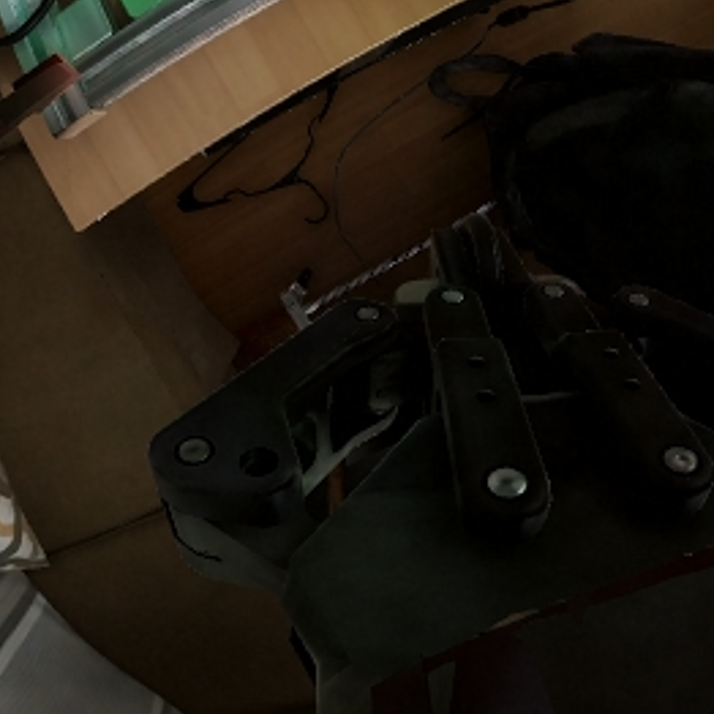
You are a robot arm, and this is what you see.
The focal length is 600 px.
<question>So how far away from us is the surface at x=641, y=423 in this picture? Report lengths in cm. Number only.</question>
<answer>8.3</answer>
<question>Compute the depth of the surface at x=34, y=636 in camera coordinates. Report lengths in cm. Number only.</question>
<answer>88.8</answer>
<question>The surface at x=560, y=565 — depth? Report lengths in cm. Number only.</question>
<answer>7.2</answer>
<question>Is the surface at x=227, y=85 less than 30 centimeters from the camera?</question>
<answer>Nope</answer>
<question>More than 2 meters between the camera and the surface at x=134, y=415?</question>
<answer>Nope</answer>
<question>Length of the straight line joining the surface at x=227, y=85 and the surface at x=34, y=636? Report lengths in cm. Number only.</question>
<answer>97.0</answer>
